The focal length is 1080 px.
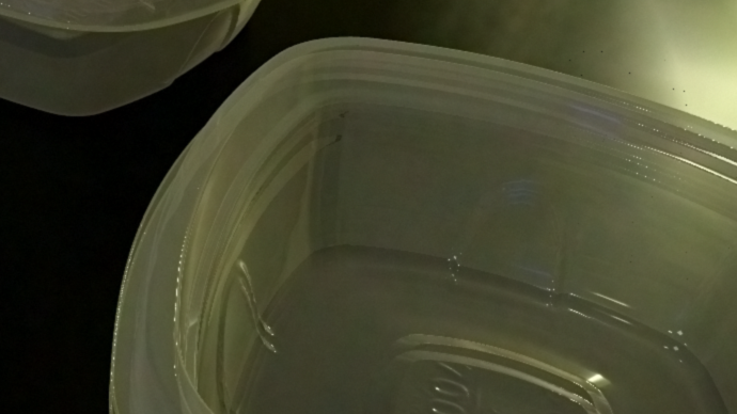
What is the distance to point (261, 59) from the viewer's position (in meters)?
0.40

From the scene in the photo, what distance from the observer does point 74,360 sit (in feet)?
0.87

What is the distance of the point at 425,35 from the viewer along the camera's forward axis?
43.9 cm

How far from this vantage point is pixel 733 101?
0.45 m

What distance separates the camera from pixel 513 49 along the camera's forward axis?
17.58 inches

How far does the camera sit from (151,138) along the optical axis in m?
0.34

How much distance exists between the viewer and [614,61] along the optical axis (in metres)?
0.46

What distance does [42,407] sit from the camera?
25.3cm
